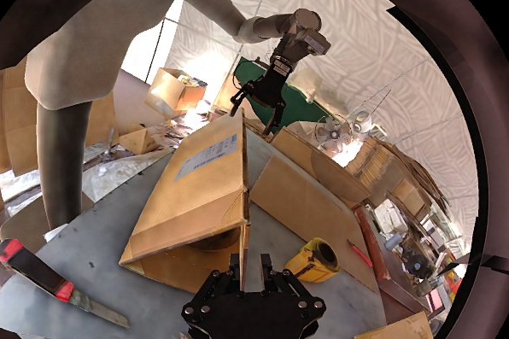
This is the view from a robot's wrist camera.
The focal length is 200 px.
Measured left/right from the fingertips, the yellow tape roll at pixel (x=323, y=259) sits 20 centimetres to the right.
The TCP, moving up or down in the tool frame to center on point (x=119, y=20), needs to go 30 centimetres up.
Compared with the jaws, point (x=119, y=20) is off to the left.
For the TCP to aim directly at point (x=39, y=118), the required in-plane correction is 39 centimetres to the left and 17 centimetres up.
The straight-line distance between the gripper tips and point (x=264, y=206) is 42 centimetres.
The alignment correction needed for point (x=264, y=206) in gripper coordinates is 6 centimetres to the right and 12 centimetres down.
